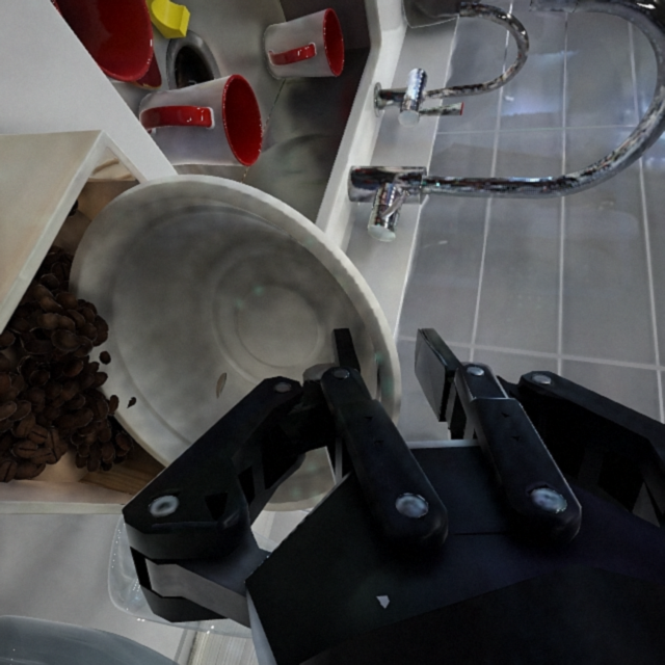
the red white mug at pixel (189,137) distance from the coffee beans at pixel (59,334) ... 34.8 cm
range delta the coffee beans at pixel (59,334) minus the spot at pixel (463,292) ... -41.5 cm
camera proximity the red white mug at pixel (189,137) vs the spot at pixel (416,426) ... the red white mug at pixel (189,137)
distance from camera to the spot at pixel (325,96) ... 67.8 cm
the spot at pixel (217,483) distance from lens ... 8.3 cm
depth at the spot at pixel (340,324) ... 20.5 cm
